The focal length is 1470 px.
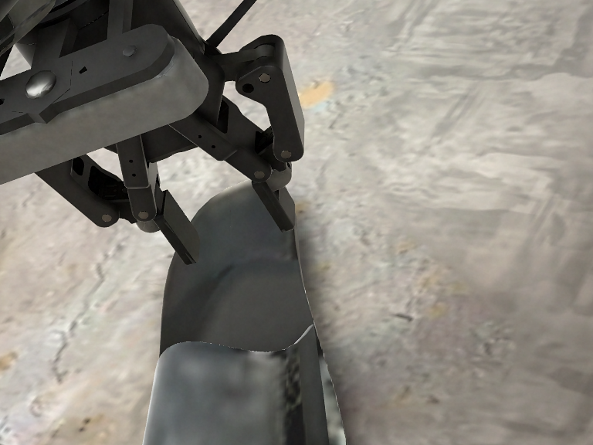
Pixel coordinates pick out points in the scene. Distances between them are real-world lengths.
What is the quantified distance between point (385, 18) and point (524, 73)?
0.14 meters

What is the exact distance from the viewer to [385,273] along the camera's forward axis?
84.3 cm

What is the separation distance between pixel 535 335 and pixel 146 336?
241mm

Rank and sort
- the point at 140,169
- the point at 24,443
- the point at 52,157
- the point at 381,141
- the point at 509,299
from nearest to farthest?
the point at 52,157 < the point at 140,169 < the point at 509,299 < the point at 24,443 < the point at 381,141

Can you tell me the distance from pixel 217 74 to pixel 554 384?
9.10 inches

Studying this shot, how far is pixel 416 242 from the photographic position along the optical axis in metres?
0.85

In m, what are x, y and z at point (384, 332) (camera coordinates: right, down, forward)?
(0.048, 0.061, 0.809)

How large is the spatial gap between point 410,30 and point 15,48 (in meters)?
0.35

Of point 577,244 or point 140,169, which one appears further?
point 577,244

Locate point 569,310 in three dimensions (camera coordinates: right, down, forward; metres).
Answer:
(0.144, 0.046, 0.773)

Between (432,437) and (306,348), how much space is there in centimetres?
8.5

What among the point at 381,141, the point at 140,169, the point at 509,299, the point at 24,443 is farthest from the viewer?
the point at 381,141

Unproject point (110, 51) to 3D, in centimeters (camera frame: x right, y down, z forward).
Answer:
(-7.6, -7.0, 60.2)

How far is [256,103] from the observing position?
3.304ft

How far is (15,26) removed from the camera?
61.8 cm

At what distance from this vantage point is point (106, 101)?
0.60 m

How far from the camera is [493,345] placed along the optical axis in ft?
2.54

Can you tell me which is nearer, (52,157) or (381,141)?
(52,157)

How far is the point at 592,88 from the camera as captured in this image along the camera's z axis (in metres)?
0.89

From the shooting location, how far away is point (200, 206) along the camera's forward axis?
94.8 cm

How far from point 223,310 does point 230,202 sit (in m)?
0.09

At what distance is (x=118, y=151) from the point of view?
2.344ft
